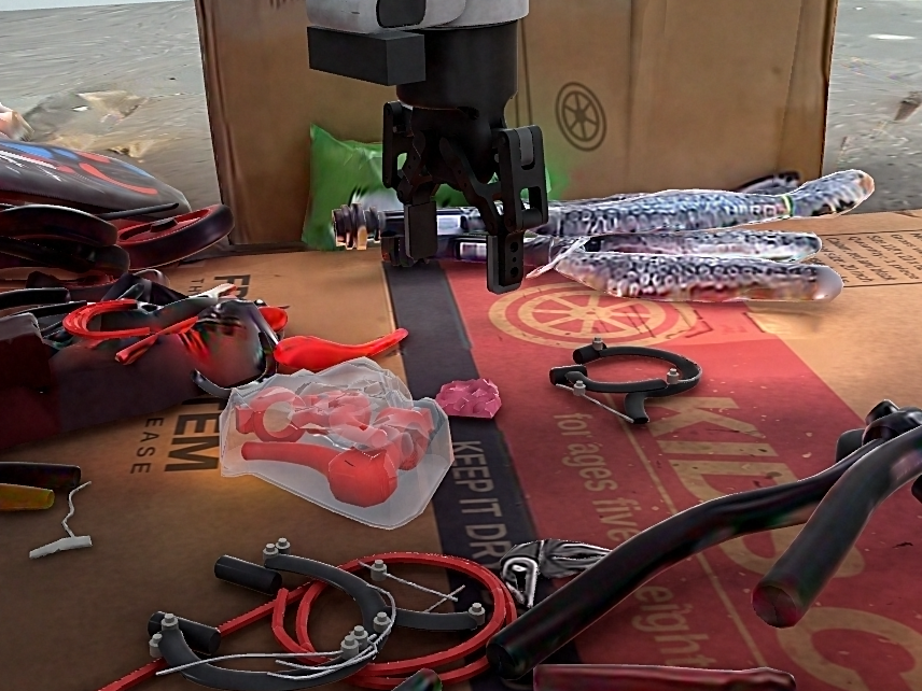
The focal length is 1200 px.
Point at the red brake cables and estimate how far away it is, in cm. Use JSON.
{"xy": [360, 676], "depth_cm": 54.6}
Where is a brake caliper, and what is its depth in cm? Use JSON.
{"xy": [175, 633], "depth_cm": 56.4}
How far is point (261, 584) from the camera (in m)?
0.619
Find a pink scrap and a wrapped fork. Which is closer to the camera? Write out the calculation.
Pink scrap: pixel (453, 403), depth ≈ 82.5 cm
Wrapped fork: pixel (720, 265), depth ≈ 99.5 cm
Depths: 82.5 < 99.5
Closer: pink scrap
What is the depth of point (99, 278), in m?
1.055
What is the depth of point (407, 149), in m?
0.804
